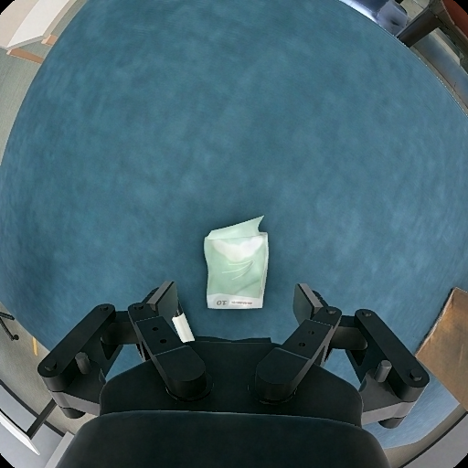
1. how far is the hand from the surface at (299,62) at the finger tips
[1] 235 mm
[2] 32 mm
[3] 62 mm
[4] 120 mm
[1]
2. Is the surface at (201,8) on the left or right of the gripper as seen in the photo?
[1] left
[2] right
[1]
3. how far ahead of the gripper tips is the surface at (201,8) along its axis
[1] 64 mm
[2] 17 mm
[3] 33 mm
[1]
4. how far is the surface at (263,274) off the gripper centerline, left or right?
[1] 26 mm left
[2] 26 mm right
[2]
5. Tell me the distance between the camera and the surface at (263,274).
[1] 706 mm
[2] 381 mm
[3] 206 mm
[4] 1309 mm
[3]
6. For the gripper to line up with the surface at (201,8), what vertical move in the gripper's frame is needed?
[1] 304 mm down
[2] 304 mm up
[2]
